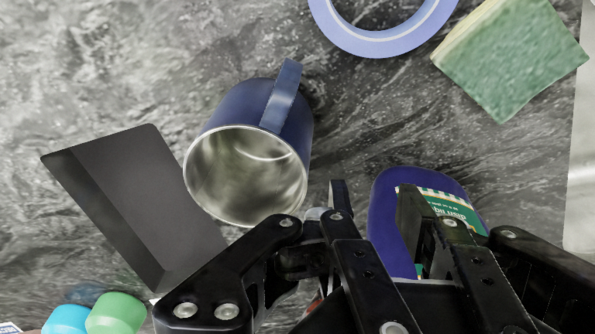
Prompt: I'd like the distance from the camera to the sponge at pixel x=527, y=42. (in millimetres) Just the number.
Response: 250

Prompt: what depth is the blue tape roll at pixel x=388, y=38 at
(in millimetres) Just the number.
Response: 248

Prompt: Ranking the blue cup at pixel x=250, y=121 and pixel x=401, y=55 by distance from the camera, which comes out farther?
Response: pixel x=401, y=55

Prompt: Depth-wise, which is further back, pixel x=396, y=25 or pixel x=523, y=257?
Response: pixel x=396, y=25

Prompt: Give me the depth of pixel x=62, y=318. (in millimetres) Just the number.
Response: 490

Prompt: Camera-to-pixel x=402, y=190 range, in millimetres? Just the number.
Response: 164

Prompt: Depth of pixel x=205, y=57 from the viewer, in millimetres? Just the number.
Response: 293

Prompt: Estimate depth: pixel x=241, y=196. (in millimetres) Just the number.
Response: 289

